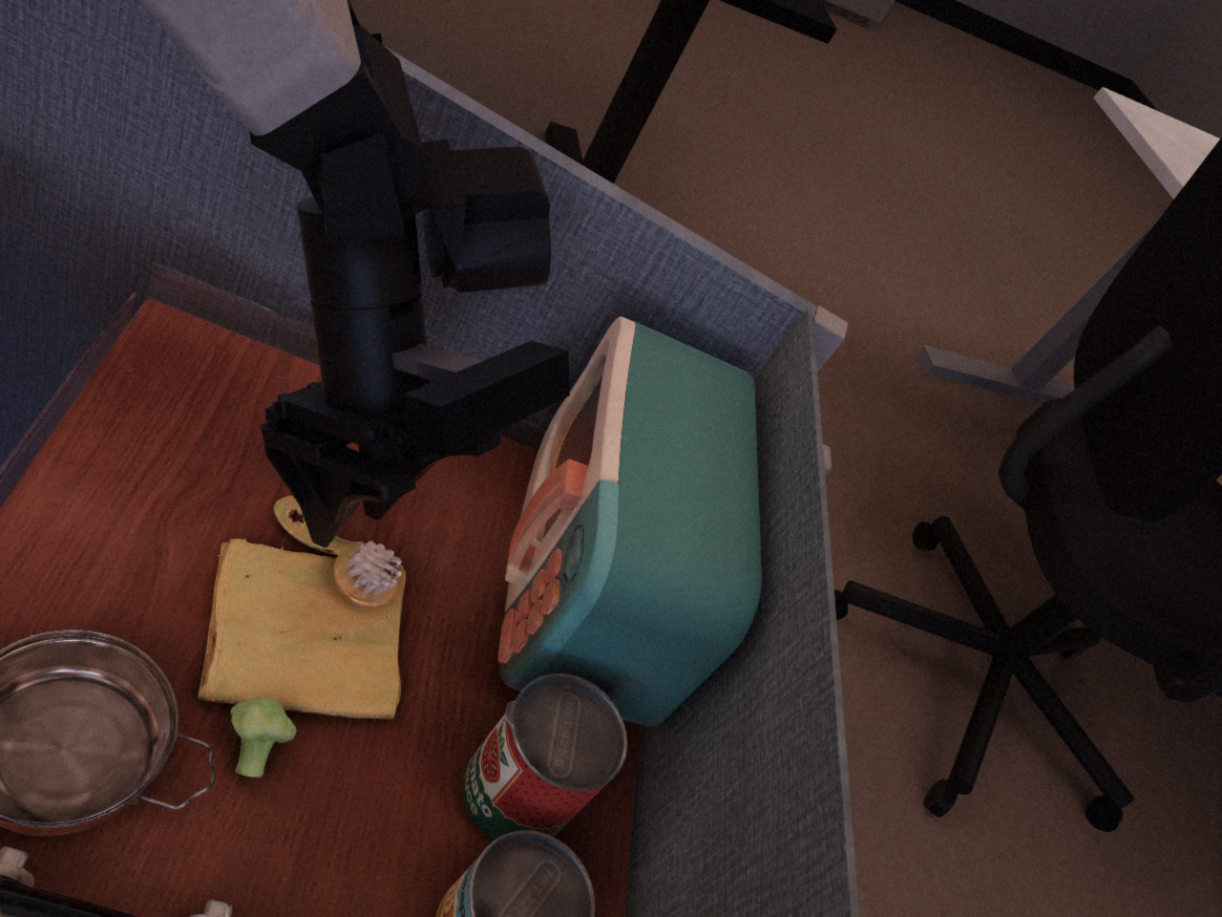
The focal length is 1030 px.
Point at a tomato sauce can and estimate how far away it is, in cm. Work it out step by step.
Location: (498, 802)
Opposite edges: (470, 758), (566, 824)
Apparent span = √((566 - 470)² + (824 - 758)²) = 116 px
True span ≈ 6.5 cm
Distance from the camera = focal length · true span / apparent span = 1030 · 6.5 / 116 = 57.7 cm
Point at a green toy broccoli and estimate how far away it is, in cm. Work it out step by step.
Location: (256, 731)
Opposite edges: (261, 697), (266, 761)
Apparent span = √((266 - 261)² + (761 - 697)²) = 64 px
True span ≈ 3.3 cm
Distance from the camera = focal length · true span / apparent span = 1030 · 3.3 / 64 = 53.1 cm
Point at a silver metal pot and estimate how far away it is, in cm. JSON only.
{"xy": [79, 767], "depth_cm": 50.2}
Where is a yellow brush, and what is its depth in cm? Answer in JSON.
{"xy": [377, 584], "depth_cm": 60.3}
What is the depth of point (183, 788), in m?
0.519
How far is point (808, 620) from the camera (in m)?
0.521
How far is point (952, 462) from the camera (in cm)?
236.3
